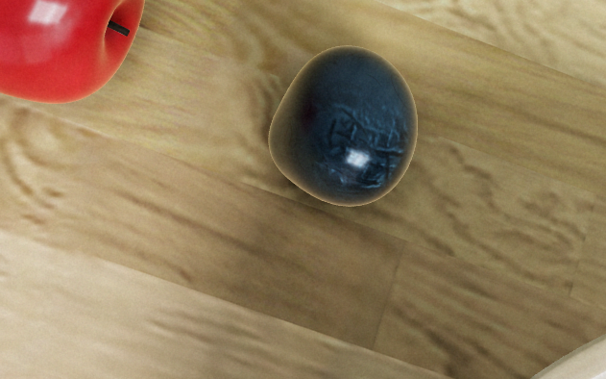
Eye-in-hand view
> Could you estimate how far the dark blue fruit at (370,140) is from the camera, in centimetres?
25.0
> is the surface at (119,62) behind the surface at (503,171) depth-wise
No
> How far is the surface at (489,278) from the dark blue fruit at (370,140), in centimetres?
10.4
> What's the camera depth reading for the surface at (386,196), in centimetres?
31.1
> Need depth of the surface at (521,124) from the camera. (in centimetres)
32.4
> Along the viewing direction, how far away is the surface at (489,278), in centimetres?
31.2
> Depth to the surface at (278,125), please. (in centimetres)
27.4
